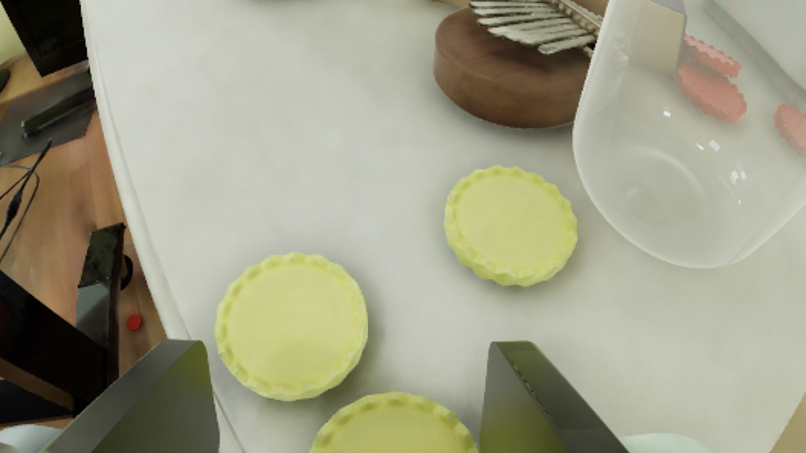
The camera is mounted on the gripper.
[request] how far ahead along the gripper direction is the brown kalimba
Give it in cm. Round it.
[reply] 6 cm.
[request] Left or right of the gripper: the brown kalimba?
[reply] Right.
[request] how far the surface at (516, 136) from gripper fingers
Give it in cm. Round it.
[reply] 9 cm.
[request] Is the gripper to the left of the surface at (770, 250) in the image?
[reply] Yes.
[request] Given the gripper's current pointing direction, how far ahead of the fingertips is the surface at (770, 250) in cm? Round it.
[reply] 3 cm.
